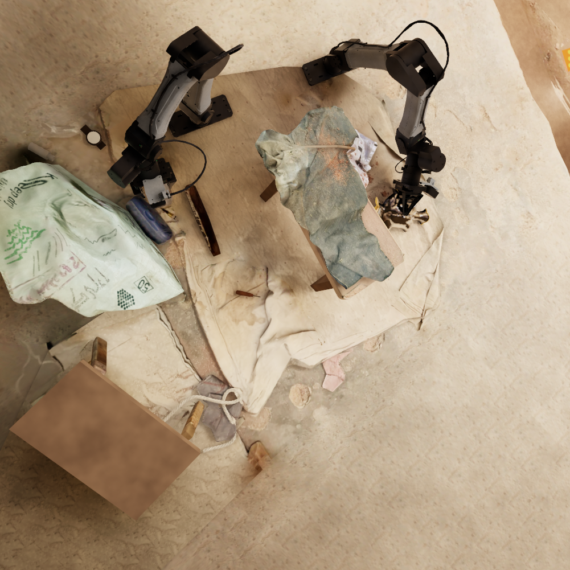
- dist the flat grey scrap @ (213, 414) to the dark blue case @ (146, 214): 2 ft
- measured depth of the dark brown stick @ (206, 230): 4 ft
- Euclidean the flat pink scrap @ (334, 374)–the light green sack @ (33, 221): 3 ft
